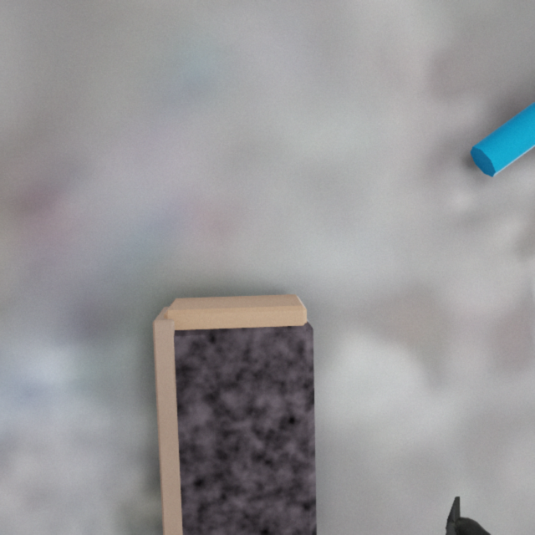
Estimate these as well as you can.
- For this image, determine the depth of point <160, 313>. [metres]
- 0.141 m.
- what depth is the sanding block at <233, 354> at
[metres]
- 0.134 m.
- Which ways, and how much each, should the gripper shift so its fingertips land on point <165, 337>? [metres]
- 0.020 m to the left, 0.012 m up, 0.050 m forward.
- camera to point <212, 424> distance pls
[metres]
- 0.136 m.
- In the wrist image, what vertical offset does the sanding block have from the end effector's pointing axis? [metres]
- 0.007 m up.
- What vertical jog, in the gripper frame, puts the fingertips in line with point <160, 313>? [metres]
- 0.013 m up.
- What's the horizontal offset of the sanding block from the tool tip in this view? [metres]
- 0.003 m to the left.
